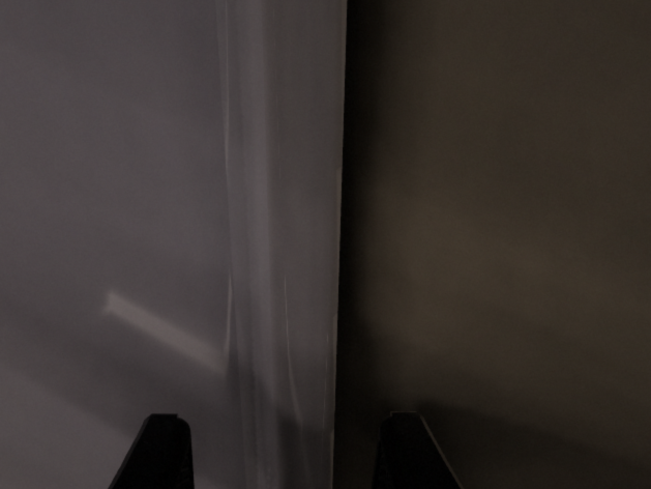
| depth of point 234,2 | 3.4 inches |
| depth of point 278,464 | 4.5 inches |
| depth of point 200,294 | 4.5 inches |
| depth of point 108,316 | 5.0 inches |
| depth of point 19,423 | 6.4 inches |
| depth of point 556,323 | 3.7 inches |
